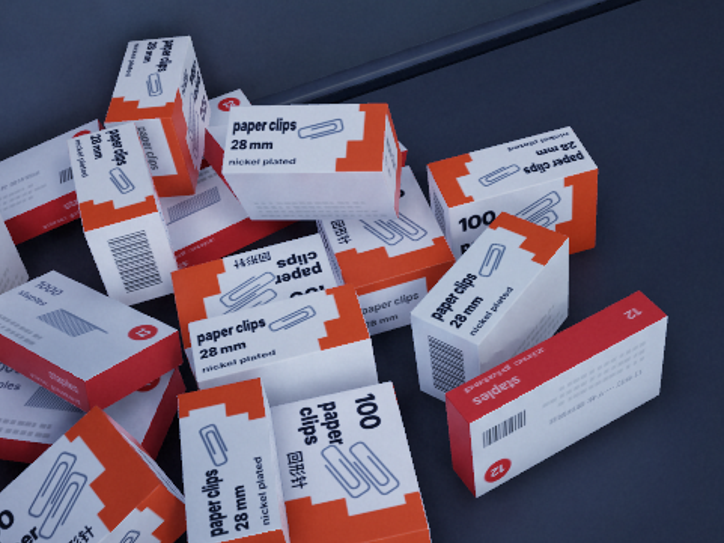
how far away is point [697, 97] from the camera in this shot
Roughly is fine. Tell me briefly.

The z-distance from the camera to point [697, 97] is 44 centimeters.

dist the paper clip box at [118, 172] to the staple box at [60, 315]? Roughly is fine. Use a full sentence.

The direct distance between the paper clip box at [118, 172] and the staple box at [60, 315] works out to 5 centimeters.

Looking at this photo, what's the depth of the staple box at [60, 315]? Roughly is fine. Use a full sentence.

The staple box at [60, 315] appears at a camera distance of 36 centimeters.

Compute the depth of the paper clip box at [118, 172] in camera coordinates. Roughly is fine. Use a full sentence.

From the lens, the paper clip box at [118, 172] is about 37 centimeters away.

